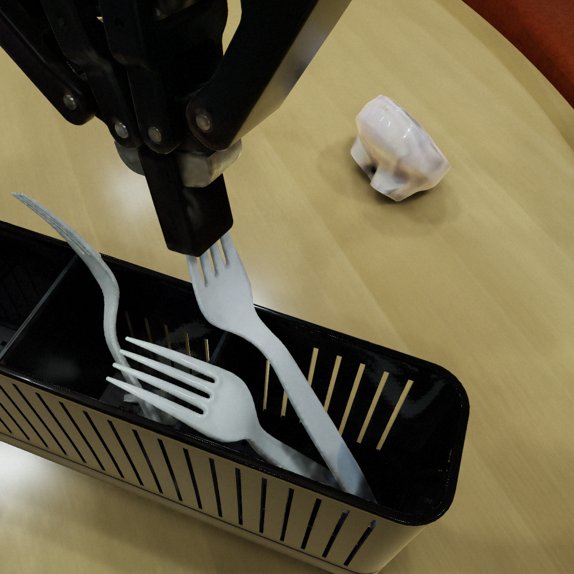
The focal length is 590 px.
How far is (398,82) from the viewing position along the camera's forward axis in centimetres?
54.2

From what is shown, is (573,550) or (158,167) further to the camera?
(573,550)

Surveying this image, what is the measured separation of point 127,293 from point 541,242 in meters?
0.308

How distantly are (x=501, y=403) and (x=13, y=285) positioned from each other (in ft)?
0.899

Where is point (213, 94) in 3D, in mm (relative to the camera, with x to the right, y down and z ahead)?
(-17, -45, 138)

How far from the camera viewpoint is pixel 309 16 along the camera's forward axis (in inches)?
4.52

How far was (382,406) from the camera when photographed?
254mm

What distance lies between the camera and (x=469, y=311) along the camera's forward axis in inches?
15.06

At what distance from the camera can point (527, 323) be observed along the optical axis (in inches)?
14.96

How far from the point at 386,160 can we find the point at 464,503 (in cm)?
22.9

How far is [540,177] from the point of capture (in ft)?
1.549

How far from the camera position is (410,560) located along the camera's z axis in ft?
0.936

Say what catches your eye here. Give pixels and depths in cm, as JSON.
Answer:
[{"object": "white fork", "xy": [232, 310], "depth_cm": 21.4}]

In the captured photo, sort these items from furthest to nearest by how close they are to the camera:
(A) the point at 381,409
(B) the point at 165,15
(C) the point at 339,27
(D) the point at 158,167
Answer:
(C) the point at 339,27 → (A) the point at 381,409 → (D) the point at 158,167 → (B) the point at 165,15

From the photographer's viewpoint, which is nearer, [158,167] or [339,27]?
[158,167]

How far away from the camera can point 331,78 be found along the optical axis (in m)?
0.538

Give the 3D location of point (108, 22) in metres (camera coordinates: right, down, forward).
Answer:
(-0.041, -0.061, 0.136)

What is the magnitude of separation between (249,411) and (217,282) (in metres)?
0.050
